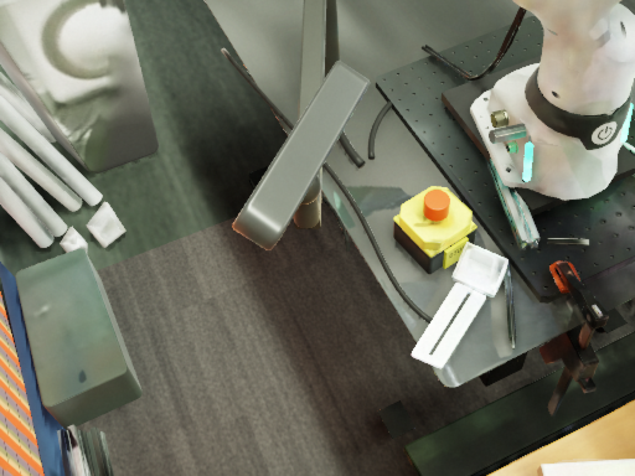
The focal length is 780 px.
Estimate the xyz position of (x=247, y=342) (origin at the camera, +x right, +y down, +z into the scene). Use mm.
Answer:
(-161, 241, 1786)

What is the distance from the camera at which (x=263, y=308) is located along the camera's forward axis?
1.836 m

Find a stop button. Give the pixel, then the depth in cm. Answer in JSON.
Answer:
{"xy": [443, 234], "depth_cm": 97.0}

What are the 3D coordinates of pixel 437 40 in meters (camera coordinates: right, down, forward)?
(0.196, -0.323, 1.272)

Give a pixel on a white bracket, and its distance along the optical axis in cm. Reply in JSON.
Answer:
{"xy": [480, 267], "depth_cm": 100.3}

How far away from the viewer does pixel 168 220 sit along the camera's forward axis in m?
2.014

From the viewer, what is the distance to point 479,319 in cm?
97.1

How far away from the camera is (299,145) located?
558 mm

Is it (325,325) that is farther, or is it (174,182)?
(174,182)

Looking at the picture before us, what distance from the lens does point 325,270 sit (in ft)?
6.181

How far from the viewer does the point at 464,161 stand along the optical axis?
1103mm

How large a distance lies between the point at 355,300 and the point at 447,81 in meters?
0.750

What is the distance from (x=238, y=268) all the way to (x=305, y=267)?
0.165 m

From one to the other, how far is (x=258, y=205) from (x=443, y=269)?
0.537 m

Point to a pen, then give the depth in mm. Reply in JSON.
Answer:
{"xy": [512, 322], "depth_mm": 953}

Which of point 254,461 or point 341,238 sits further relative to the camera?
point 341,238

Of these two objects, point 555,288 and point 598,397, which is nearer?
point 555,288

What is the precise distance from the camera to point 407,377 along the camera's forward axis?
170.8 centimetres

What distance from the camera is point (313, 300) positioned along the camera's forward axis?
1838 millimetres

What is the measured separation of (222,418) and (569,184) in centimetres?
97.9
